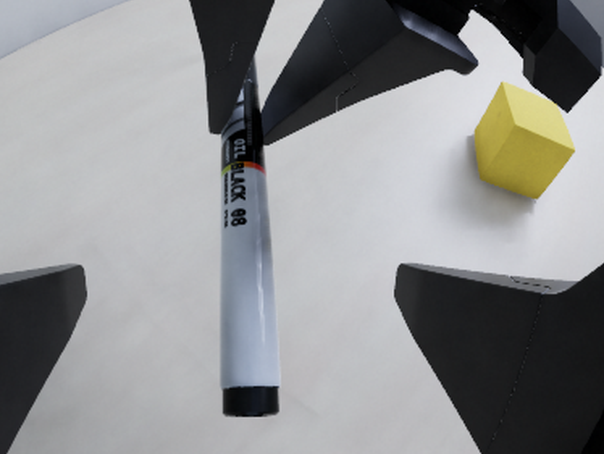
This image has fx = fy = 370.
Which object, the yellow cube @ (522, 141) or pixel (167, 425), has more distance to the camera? The yellow cube @ (522, 141).
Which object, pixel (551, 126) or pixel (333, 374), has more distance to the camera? Pixel (551, 126).
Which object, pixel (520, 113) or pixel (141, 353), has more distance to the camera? Pixel (520, 113).
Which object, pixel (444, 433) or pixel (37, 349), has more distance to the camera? Pixel (444, 433).
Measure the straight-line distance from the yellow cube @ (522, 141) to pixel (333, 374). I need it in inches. 7.9 inches.
